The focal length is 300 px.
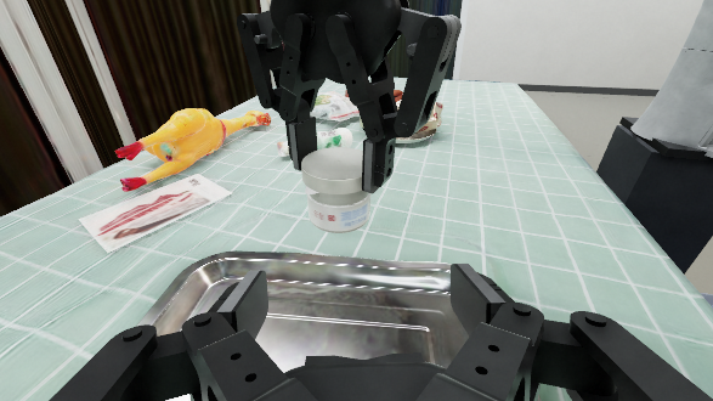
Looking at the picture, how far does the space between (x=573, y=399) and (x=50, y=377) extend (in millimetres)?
288

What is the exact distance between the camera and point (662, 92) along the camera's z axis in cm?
52.0

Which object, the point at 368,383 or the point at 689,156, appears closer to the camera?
the point at 368,383

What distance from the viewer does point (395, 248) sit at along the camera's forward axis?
0.305m

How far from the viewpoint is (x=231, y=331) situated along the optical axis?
0.093 meters

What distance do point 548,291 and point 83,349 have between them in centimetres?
35.6

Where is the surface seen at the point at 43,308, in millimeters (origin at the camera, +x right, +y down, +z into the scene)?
(-252, 85, 241)

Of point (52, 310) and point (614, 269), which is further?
point (614, 269)

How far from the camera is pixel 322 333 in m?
0.226

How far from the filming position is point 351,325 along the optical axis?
0.232 metres

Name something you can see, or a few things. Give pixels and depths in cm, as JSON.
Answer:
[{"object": "picture card", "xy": [194, 188], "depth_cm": 39.6}, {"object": "jar", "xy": [321, 215], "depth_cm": 21.6}]

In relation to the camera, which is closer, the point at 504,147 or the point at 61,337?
the point at 61,337

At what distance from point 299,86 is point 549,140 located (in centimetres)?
52.1

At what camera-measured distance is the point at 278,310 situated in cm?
24.1

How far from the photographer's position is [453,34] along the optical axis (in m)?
0.141

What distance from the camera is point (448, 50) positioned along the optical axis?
0.146 meters

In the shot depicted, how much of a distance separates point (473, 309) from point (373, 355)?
11.7 centimetres

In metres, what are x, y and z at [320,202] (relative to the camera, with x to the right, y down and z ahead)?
(-0.026, 0.000, 0.212)
